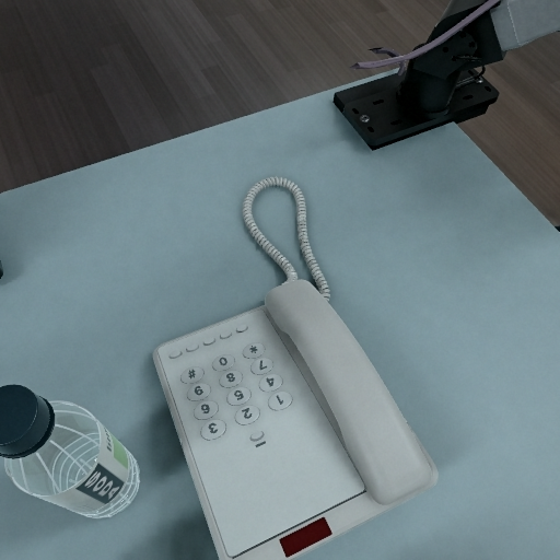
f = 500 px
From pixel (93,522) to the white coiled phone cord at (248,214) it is 32 centimetres.
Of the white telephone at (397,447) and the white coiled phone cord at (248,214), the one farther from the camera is the white coiled phone cord.
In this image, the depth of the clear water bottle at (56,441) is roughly 27 centimetres.
